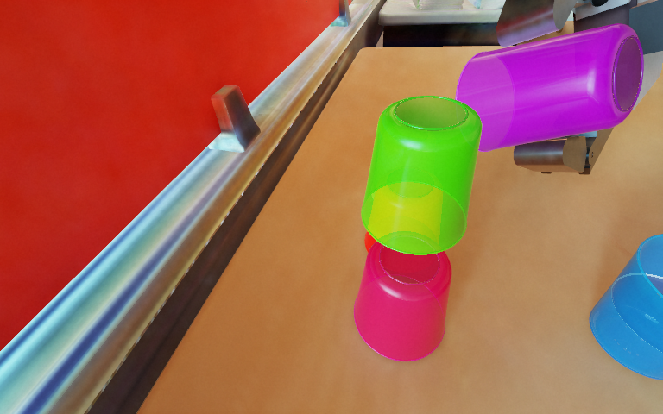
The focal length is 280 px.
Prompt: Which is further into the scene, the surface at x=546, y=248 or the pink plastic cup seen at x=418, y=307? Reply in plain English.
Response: The surface at x=546, y=248 is further.

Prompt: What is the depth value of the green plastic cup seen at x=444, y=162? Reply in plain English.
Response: Somewhere near 14.7cm.

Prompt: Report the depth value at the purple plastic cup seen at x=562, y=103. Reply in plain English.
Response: I'd say 16.5cm.

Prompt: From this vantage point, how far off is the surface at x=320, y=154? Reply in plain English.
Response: I'd say 43.6cm.

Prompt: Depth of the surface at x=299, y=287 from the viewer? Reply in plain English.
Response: I'd estimate 27.5cm.

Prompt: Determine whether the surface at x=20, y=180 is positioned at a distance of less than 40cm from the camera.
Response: Yes.

